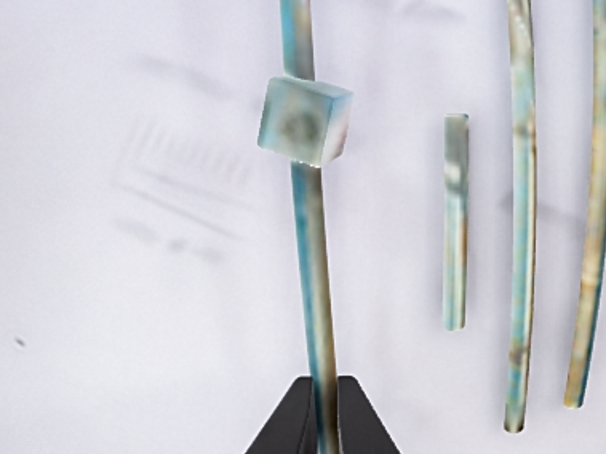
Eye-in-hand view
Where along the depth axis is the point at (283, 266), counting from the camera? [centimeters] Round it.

approx. 12 centimeters

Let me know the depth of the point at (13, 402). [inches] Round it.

approx. 5 inches

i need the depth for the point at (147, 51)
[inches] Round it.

approx. 4 inches

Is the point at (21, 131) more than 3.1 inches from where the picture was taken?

yes

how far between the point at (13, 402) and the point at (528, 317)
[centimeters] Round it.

approx. 14 centimeters

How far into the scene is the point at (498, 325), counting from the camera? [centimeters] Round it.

approx. 12 centimeters

